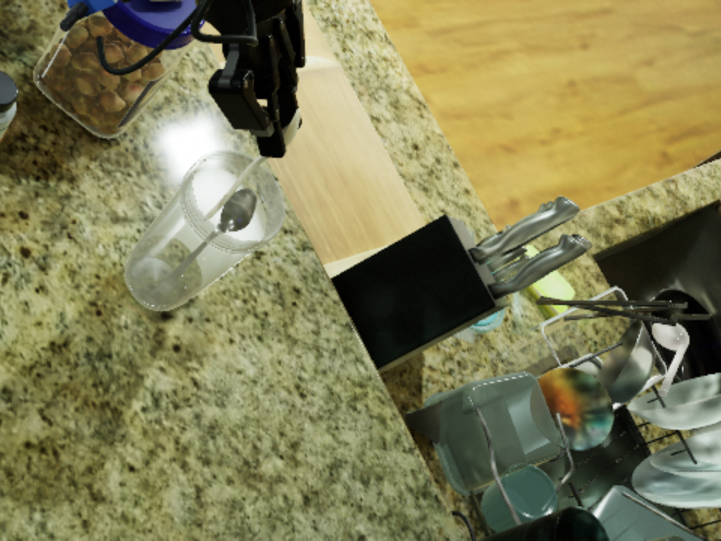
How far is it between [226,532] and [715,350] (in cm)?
132.7

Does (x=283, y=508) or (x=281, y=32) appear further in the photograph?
(x=283, y=508)

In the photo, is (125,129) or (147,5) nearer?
(147,5)

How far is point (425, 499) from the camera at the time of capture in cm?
108.0

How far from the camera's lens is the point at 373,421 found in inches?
42.69

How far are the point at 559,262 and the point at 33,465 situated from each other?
0.62 m

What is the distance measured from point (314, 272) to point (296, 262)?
26 millimetres

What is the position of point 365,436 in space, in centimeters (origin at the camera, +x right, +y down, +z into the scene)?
(0.6, 18.6, 106.9)

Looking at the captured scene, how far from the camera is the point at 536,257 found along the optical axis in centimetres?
112.4

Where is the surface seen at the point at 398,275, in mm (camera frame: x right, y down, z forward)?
(46, 6, 1158)

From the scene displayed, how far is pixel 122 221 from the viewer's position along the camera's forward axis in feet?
3.30

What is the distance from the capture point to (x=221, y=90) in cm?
68.3

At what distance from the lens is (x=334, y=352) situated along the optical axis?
43.10 inches

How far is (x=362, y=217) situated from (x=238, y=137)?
0.26m

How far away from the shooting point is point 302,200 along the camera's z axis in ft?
4.26

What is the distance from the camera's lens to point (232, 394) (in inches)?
39.08

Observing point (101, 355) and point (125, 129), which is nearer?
point (101, 355)
